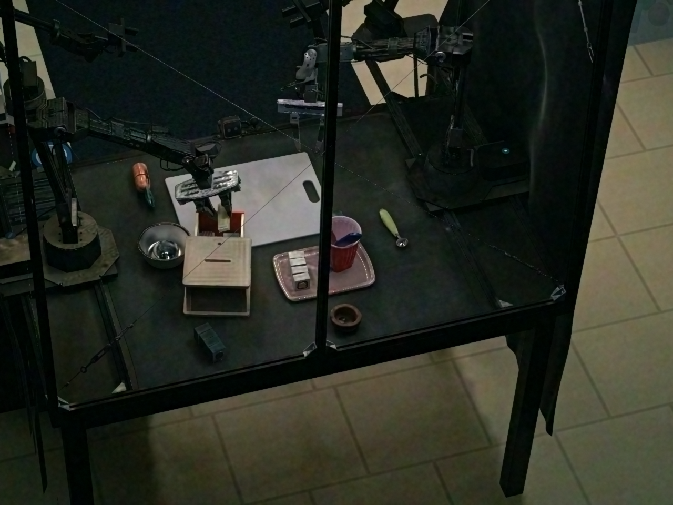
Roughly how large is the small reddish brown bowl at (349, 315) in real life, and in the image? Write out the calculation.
Actual span ~ 7.2 cm
Edges: (329, 318), (361, 318)
Span in pixels = 361 - 329 = 32 px
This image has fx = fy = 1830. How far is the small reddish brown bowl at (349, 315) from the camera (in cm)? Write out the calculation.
Distance from the camera = focal length * actual span / span in pixels = 1830 * 7.2 / 32 = 411.8 cm
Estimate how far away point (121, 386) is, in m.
4.00
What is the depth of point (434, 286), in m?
4.26
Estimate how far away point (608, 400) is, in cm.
502.0
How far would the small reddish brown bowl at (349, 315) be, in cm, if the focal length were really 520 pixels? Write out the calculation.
Distance from the camera = focal length * actual span / span in pixels = 520 * 7.2 / 32 = 117.0 cm
